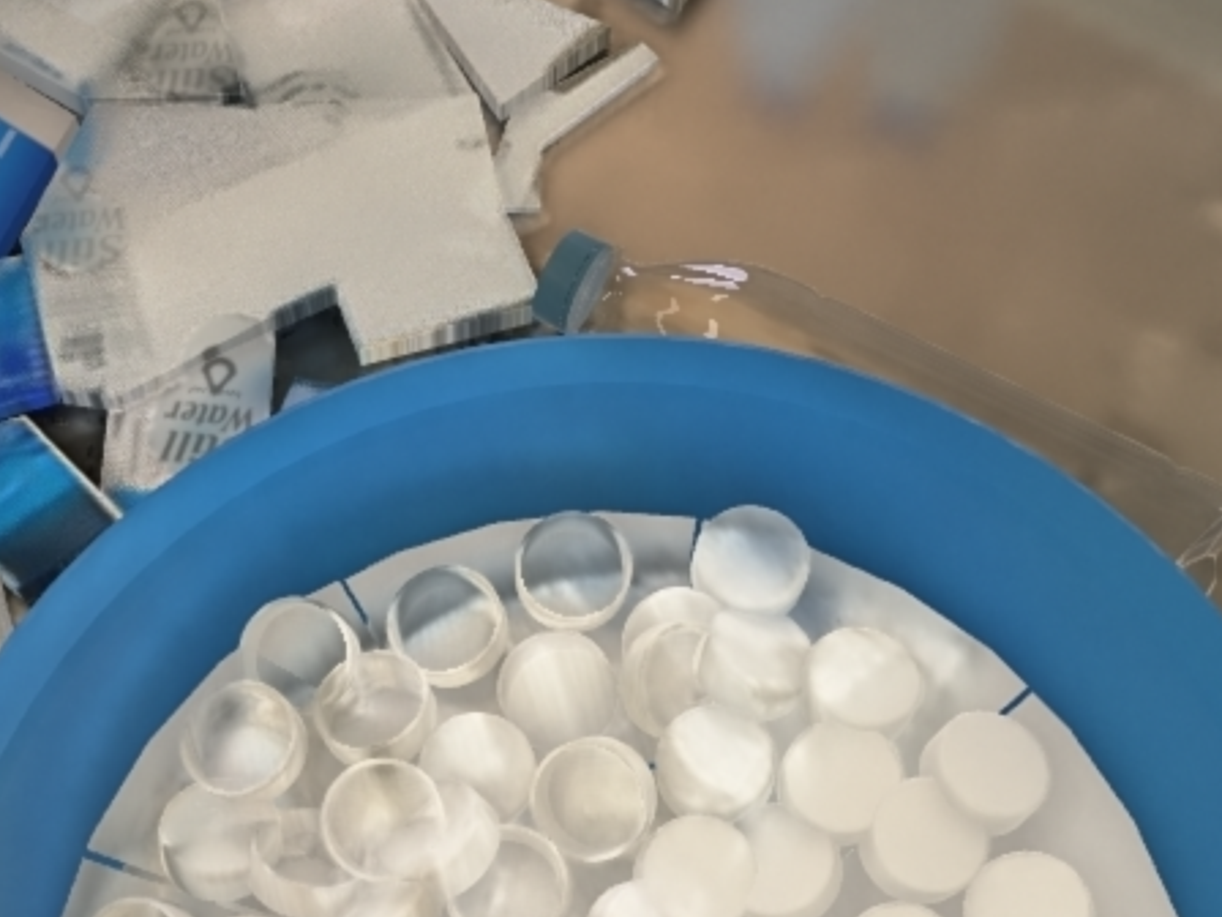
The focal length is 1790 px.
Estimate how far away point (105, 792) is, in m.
0.448
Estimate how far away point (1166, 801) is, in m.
0.432
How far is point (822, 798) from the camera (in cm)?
42.8
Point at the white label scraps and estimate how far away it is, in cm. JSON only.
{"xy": [402, 238], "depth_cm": 54.7}
